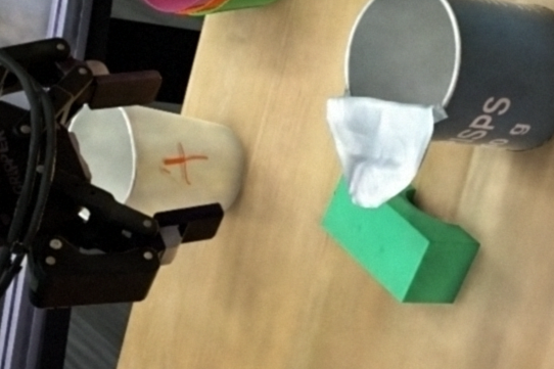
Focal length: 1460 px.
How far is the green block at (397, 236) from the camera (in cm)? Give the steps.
Actual size ~ 8.4 cm
Endpoints: (337, 185), (459, 289)
Apparent size = sqrt((459 - 337)**2 + (289 - 185)**2) = 160 px
Depth = focal length * actual size / apparent size = 1460 * 8.4 / 160 = 76.7 cm
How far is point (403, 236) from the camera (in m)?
0.736
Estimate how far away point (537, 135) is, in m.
0.707
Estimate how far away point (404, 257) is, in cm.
73.4
